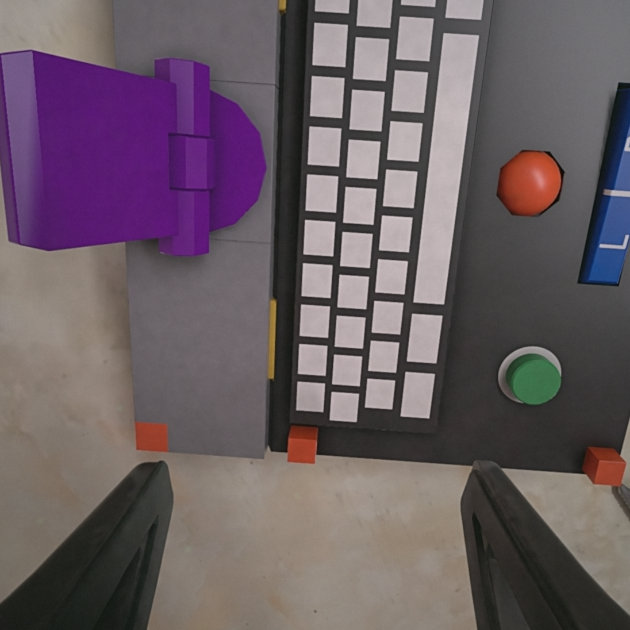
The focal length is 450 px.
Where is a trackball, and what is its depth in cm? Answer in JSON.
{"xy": [531, 190], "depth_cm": 13.9}
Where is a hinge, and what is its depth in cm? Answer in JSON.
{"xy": [197, 157], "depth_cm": 12.4}
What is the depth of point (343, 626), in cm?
24.3
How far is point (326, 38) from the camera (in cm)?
12.9
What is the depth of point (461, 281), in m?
0.15
